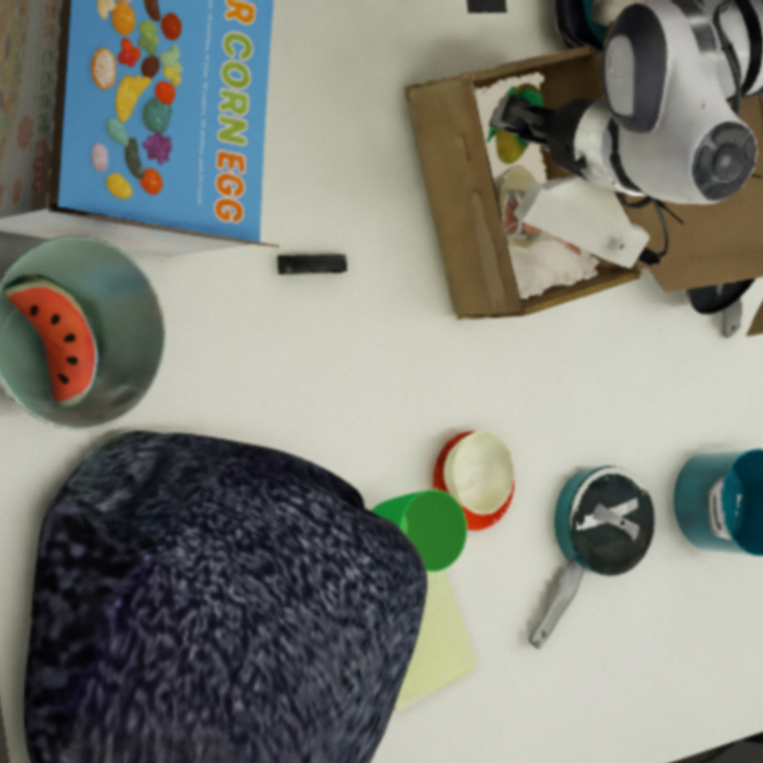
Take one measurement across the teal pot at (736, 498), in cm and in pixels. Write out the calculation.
Real span ≈ 11.1 cm
Opposite edges: (741, 449), (741, 555)
Apparent span = 555 - 449 = 106 px
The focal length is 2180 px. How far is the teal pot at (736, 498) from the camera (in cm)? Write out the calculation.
Depth = focal length × real span / apparent span = 2180 × 11.1 / 106 = 228.3 cm
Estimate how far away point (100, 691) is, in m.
1.796
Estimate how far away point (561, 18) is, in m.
2.228
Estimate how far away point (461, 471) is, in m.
2.163
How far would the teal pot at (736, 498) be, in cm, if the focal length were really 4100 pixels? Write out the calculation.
Depth = focal length × real span / apparent span = 4100 × 11.1 / 106 = 429.3 cm
